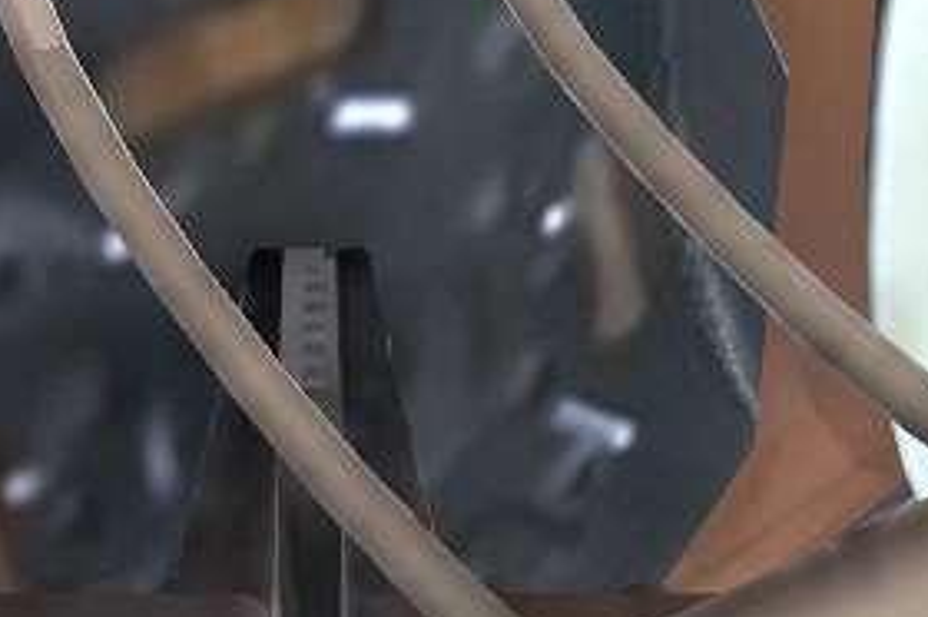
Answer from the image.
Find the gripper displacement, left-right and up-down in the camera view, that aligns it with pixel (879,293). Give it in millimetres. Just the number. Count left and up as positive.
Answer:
-61, +3
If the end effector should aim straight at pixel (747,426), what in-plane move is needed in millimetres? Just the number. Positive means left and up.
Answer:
-58, -30
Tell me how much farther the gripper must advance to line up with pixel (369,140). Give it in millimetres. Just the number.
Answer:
6
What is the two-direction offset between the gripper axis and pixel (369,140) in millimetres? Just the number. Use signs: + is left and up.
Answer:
-6, +21
